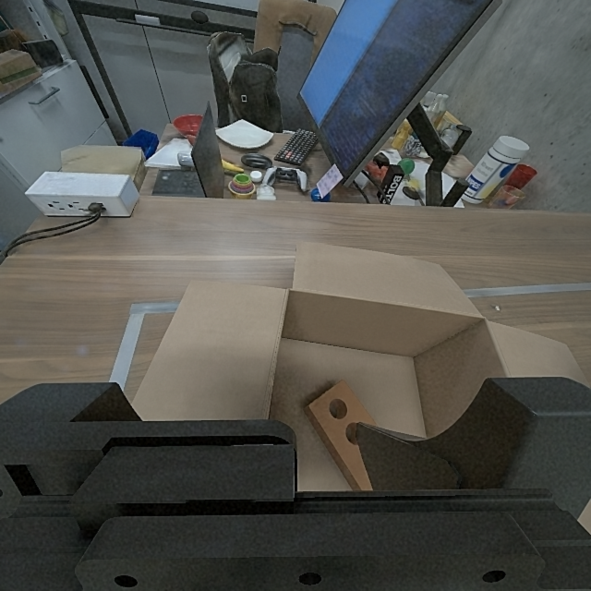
Ignoring left-right and up-down, how far ahead of the fingers along the gripper's pointing direction is the surface at [489, 313] (inches)? Round it. Tell me briefly. 11 inches.
Ignoring left-right and up-down, how far ahead of the fingers along the gripper's pointing direction is the surface at [19, 390] (inches)? Round it. Tell me briefly. 4 inches.
Ignoring left-right and up-down, how far ahead of the fingers along the gripper's pointing direction is the surface at [151, 350] (inches)? Round it. Tell me briefly. 6 inches.
